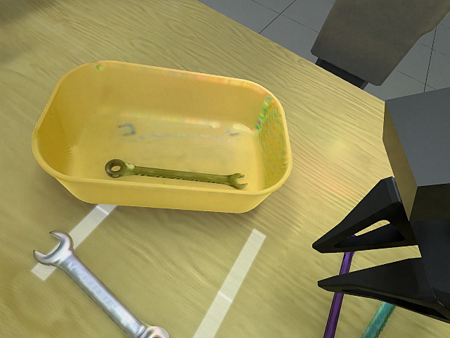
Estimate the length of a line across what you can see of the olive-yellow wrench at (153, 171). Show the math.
True size ≈ 15.3 cm
Opposite edges: (104, 167), (236, 180)
Size in pixels = sqrt((236 - 104)^2 + (180 - 167)^2) = 133 px
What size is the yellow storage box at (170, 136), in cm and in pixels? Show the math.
True size ≈ 25.5 cm
Opposite edges: (35, 127), (290, 144)
Size in pixels = sqrt((290 - 35)^2 + (144 - 127)^2) = 256 px
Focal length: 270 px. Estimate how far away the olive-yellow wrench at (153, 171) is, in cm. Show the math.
Depth = focal length * true size / size in pixels = 270 * 15.3 / 133 = 31.1 cm
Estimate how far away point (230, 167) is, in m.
0.345
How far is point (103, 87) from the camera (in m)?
0.333
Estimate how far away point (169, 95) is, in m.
0.350
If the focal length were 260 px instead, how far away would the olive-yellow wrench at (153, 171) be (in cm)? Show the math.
Depth = focal length * true size / size in pixels = 260 * 15.3 / 133 = 29.9 cm
